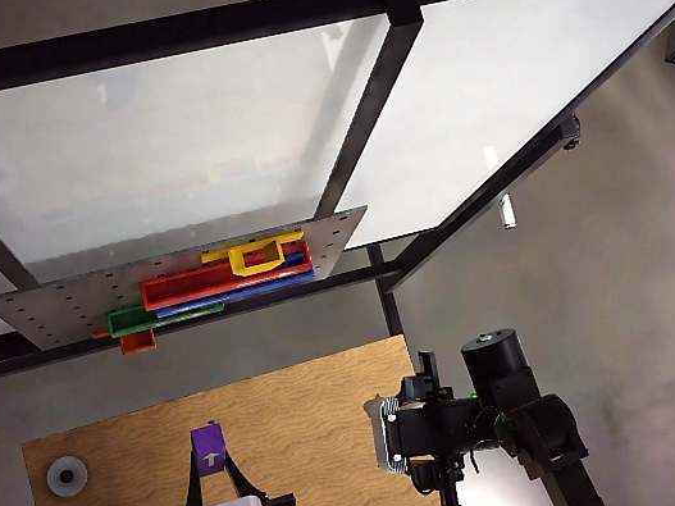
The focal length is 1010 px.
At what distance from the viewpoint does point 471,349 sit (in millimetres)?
1032

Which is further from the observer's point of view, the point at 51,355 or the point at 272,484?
the point at 51,355

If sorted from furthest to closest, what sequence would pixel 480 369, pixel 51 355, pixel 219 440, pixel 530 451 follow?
pixel 51 355, pixel 219 440, pixel 480 369, pixel 530 451

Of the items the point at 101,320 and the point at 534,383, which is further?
the point at 101,320

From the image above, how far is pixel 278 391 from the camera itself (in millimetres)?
1411

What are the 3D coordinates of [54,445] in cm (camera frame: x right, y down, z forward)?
(-37.7, 25.6, 135.9)

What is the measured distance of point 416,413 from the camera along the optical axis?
1.06 m

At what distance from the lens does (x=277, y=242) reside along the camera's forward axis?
3.507 feet

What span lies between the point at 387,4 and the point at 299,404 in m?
0.89

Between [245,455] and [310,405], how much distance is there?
11.2cm

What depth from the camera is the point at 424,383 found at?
1.10m

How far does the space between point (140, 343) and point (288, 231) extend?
0.40 meters

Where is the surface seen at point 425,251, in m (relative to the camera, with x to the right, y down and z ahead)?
(0.147, -0.002, 1.685)

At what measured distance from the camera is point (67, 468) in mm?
1351

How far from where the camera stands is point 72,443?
1362mm

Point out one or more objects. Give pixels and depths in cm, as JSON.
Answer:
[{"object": "purple chute", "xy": [210, 459], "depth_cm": 119.4}, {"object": "dish", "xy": [73, 486], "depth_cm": 134.6}, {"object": "red chute", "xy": [195, 286], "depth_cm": 113.3}, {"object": "yellow hopper", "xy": [273, 246], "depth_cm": 107.5}, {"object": "pegboard", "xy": [42, 314], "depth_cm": 113.7}]

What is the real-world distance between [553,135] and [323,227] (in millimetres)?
266

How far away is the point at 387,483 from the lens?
1403 mm
